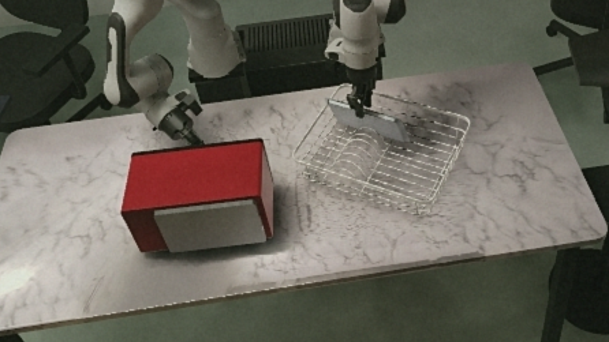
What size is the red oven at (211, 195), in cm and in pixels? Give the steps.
Real size ≈ 35.6 cm
Edge pixels: (121, 206), (273, 188)
Apparent size = √((273 - 121)² + (206 - 188)²) = 153 px
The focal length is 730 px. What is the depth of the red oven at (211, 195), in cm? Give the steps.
Distance from the camera = focal length × real size / apparent size = 730 × 35.6 / 153 = 169.9 cm
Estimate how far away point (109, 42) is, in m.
1.763
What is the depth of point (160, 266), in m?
1.774
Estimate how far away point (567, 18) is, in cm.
285.0
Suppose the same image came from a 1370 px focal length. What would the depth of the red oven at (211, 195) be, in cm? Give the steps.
Distance from the camera = focal length × real size / apparent size = 1370 × 35.6 / 153 = 318.8 cm
